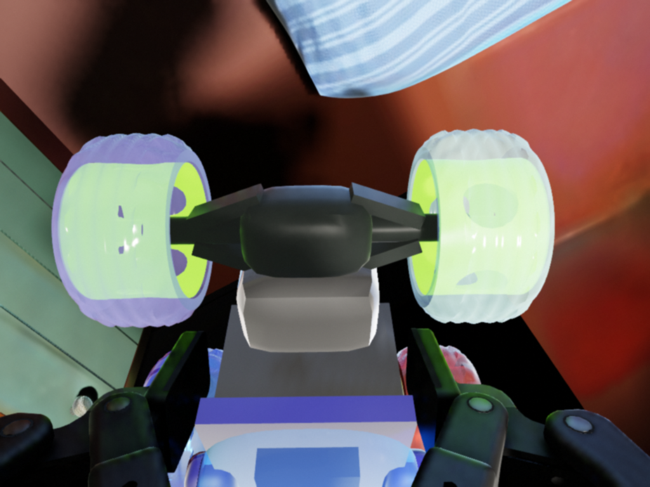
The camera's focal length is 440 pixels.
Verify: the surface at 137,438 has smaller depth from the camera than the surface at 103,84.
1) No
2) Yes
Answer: 2)
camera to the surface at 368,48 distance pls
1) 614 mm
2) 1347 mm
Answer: 1)
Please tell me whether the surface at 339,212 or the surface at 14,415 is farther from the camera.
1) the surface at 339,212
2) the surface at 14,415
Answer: 1)
